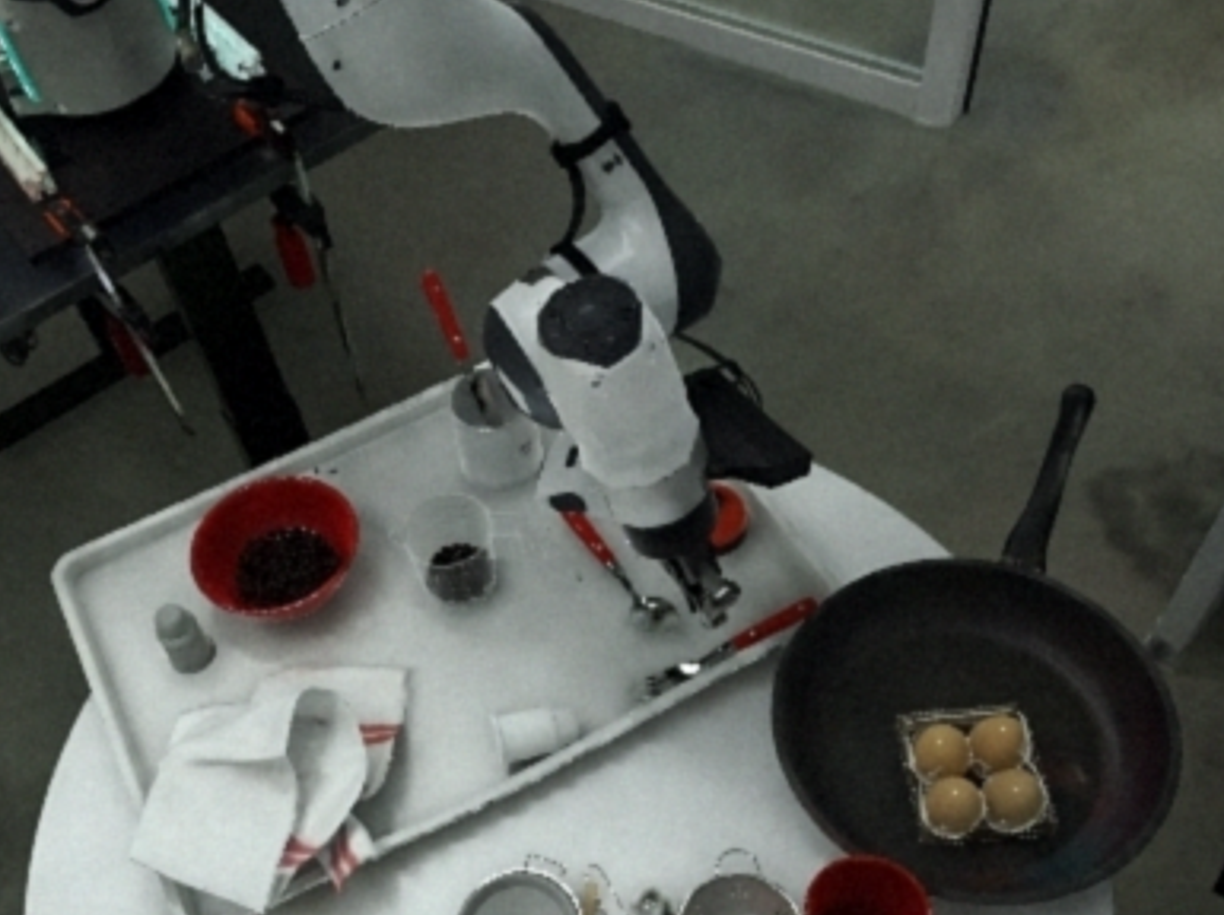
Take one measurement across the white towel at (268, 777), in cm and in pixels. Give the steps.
Actual span ~ 18.8 cm
Opposite edges: (162, 758), (370, 797)
Apparent span = sqrt((370 - 162)**2 + (797 - 758)**2) = 212 px
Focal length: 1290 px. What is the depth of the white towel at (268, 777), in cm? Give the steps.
Depth = focal length * actual span / apparent span = 1290 * 18.8 / 212 = 114.4 cm
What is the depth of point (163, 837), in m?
1.074
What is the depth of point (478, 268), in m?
2.501
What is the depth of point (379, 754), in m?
1.119
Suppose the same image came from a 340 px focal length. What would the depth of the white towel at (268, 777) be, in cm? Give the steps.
Depth = focal length * actual span / apparent span = 340 * 18.8 / 212 = 30.2 cm
